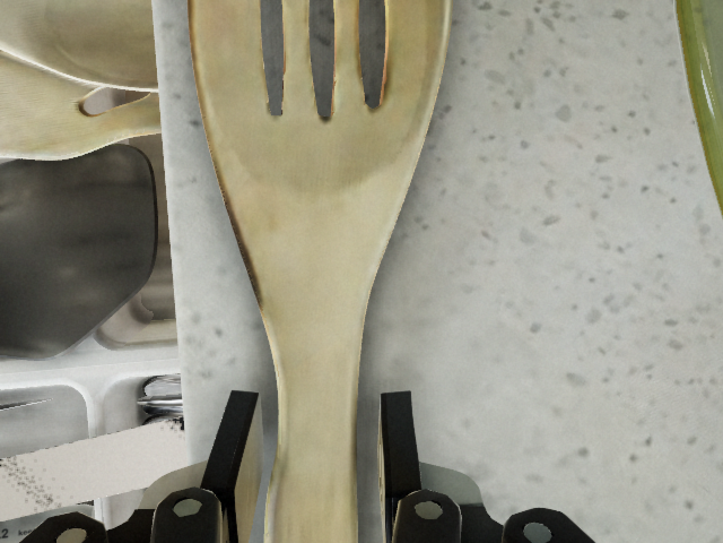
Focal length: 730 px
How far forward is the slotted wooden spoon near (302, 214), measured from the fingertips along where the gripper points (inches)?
0.4 inches.
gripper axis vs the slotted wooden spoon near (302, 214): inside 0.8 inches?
No.
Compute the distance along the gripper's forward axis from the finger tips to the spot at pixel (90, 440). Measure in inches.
3.4 inches.
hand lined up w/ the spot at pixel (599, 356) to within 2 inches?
No.
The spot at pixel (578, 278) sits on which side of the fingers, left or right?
Right.
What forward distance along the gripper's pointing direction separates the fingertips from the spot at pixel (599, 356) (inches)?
0.9 inches.
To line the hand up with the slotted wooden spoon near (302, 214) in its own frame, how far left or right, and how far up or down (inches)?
Left: 0.1 inches, up: 2.0 inches.
